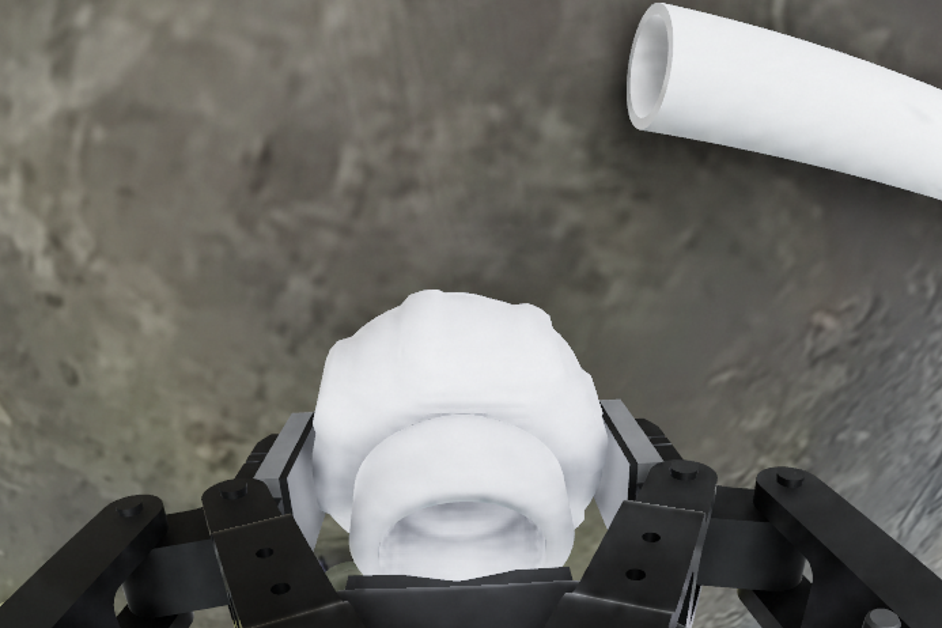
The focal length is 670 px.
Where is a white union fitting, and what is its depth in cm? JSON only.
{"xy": [415, 409], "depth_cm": 12.5}
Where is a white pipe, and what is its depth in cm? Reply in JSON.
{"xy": [791, 76], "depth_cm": 13.2}
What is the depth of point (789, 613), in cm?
10.2
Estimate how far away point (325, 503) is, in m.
0.14
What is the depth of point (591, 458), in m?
0.14
